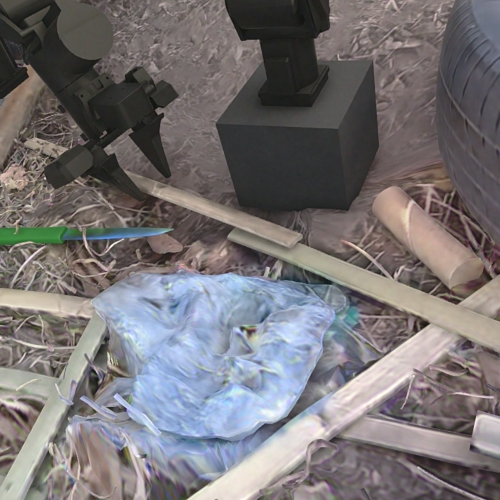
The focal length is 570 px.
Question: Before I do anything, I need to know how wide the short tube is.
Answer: About 38 millimetres.

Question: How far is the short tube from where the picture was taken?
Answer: About 528 millimetres.

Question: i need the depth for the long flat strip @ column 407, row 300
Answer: About 519 millimetres.

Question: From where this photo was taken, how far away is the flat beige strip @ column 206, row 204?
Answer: About 671 millimetres.

